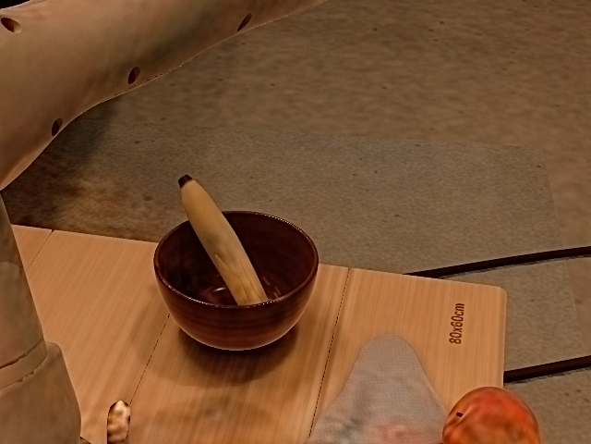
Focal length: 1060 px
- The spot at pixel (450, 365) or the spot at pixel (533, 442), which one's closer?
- The spot at pixel (533, 442).
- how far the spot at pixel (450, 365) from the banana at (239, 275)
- 0.198 metres.
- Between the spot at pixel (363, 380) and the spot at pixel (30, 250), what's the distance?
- 0.369 metres.
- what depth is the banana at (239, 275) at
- 0.928 metres.
